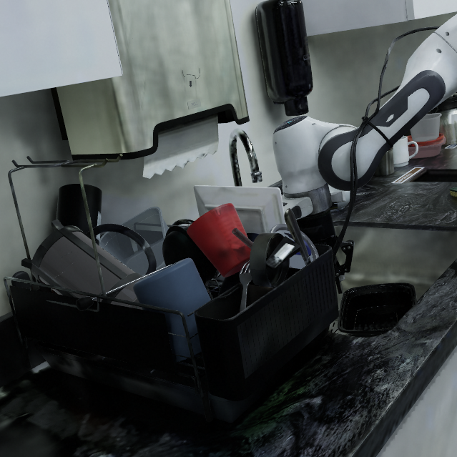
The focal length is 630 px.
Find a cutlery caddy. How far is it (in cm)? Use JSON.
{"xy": [257, 352], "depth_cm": 79.7}
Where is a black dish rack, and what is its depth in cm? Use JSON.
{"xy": [128, 351], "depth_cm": 86.2}
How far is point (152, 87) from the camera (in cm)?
102.2
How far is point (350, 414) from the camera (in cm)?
79.8
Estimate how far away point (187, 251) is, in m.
0.925
